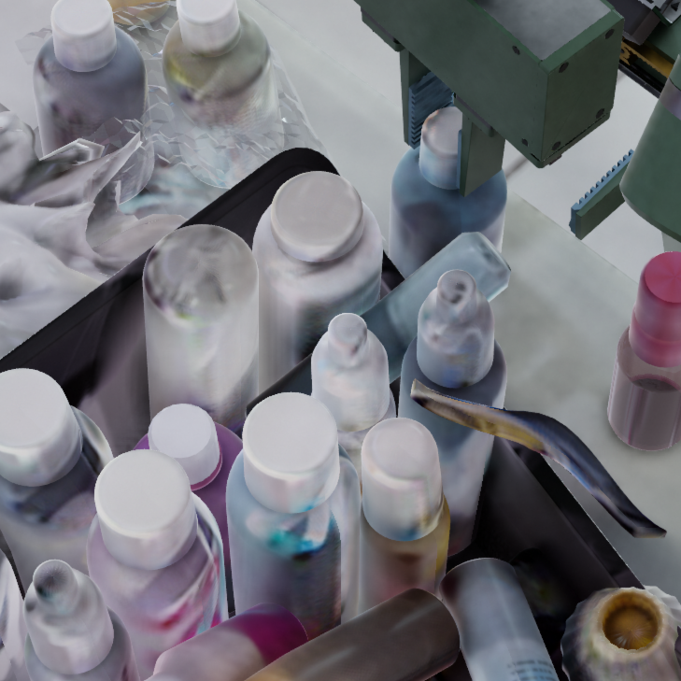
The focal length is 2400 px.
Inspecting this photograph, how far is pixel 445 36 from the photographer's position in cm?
102.0

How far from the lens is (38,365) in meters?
1.060

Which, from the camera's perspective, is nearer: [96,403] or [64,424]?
[64,424]

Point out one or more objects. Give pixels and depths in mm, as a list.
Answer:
- olive bottle (216,101): 1193 mm
- grey bottle (73,98): 1187 mm

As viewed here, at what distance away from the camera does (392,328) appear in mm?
1053

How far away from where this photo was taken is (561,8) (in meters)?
0.980

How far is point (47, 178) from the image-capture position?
1.191 meters

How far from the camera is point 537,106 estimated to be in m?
0.990

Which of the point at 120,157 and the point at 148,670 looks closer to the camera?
the point at 148,670

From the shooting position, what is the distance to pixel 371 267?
3.455 ft

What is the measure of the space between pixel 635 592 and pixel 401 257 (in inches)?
9.89

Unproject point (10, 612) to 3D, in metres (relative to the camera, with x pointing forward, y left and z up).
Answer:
(1.008, 0.138, -0.114)

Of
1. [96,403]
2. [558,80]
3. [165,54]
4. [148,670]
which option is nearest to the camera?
[558,80]

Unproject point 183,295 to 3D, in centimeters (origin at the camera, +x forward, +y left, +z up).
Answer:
(102.5, 6.7, 1.9)

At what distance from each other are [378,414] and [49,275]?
0.679 ft

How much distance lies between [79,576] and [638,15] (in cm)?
41.7

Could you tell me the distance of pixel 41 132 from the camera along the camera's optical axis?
4.039 feet

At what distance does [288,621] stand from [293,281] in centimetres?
14.7
